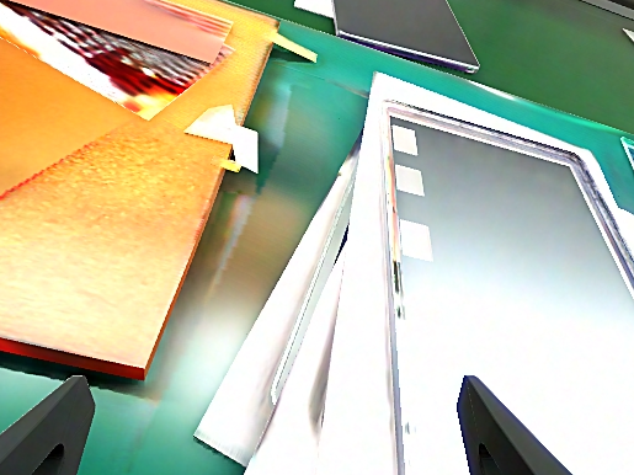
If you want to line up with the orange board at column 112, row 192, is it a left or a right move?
From the hand's current position, the orange board at column 112, row 192 is to the left.
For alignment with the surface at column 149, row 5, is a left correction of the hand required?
Yes
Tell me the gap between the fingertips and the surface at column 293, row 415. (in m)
Measured from the fingertips, the surface at column 293, row 415 is 0.070 m away.
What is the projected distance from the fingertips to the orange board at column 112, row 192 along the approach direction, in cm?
In the pointing direction, the distance still to close between the jaws and the orange board at column 112, row 192 is 10.7 cm.
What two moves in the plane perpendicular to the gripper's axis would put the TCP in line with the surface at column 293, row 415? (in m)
The sideways and vertical offset from the gripper's axis to the surface at column 293, row 415 is 0.003 m right and 0.061 m down.
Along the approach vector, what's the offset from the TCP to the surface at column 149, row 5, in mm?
To be level with the surface at column 149, row 5, the gripper must still advance 265 mm.
